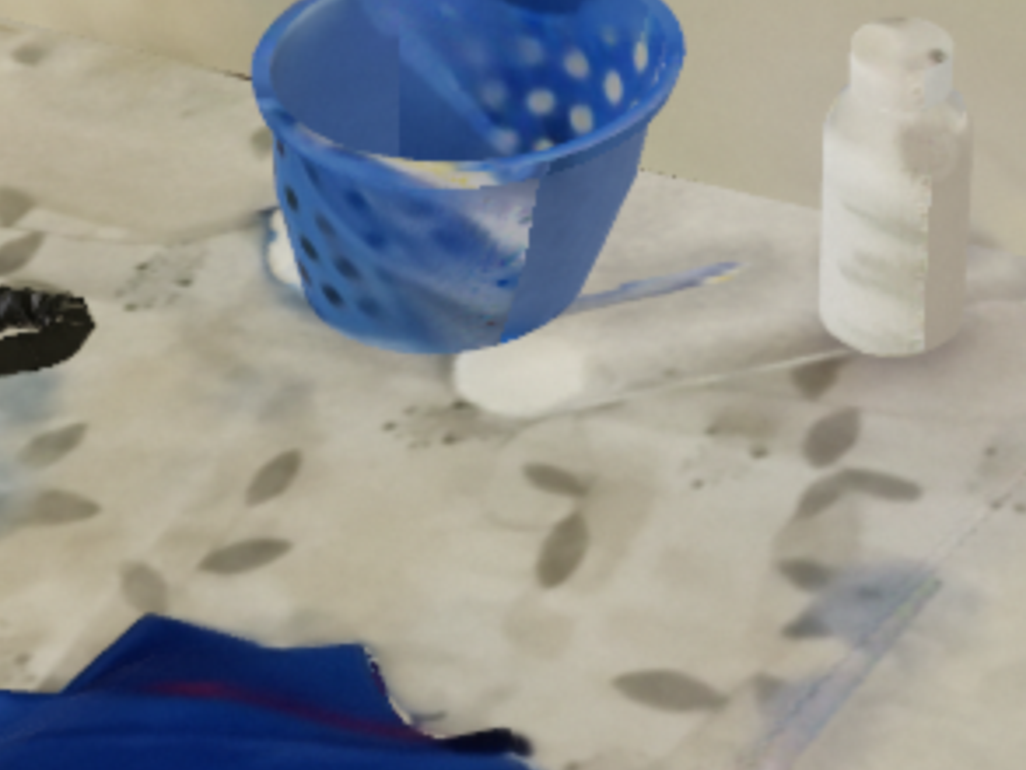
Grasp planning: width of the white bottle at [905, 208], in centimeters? I'd say 4.5 cm.
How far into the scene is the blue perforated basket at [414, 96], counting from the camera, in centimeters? Roughly 83.5 cm.
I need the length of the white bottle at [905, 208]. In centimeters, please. Best guess, 10.9 cm.
